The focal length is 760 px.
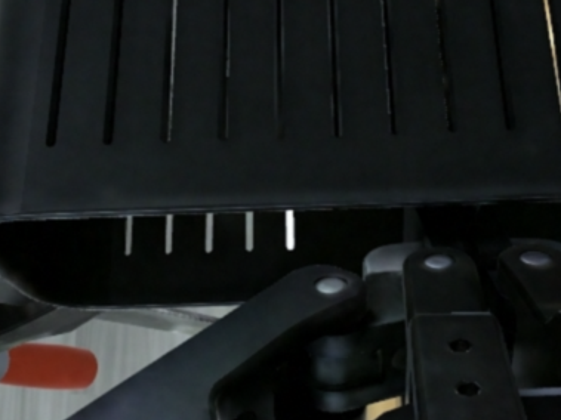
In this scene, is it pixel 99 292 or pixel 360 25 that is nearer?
pixel 360 25

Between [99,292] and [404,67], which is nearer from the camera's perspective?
[404,67]

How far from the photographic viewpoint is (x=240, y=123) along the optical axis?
0.135m

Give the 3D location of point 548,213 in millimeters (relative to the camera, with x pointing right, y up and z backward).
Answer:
(66, -1, -187)

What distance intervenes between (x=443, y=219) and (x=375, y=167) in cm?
2.2

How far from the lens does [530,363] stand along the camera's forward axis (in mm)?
113

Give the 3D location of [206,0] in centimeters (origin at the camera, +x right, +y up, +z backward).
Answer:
(-1.4, 3.9, -14.6)

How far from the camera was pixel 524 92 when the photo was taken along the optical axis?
0.135 m

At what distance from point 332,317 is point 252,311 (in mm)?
12

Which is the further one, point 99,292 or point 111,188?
point 99,292

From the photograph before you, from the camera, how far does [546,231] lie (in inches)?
7.30

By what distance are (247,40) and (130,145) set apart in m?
0.029

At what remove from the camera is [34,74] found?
0.141 m

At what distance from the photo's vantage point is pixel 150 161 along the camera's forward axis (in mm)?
133

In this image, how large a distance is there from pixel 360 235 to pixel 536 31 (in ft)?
0.218

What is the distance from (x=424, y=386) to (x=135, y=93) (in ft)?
0.255

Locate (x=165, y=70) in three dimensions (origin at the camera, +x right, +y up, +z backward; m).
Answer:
(-0.021, 0.025, -0.141)

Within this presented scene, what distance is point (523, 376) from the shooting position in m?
0.116

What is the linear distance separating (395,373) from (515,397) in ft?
0.127

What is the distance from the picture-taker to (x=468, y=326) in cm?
10.0

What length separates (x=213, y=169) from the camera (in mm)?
132
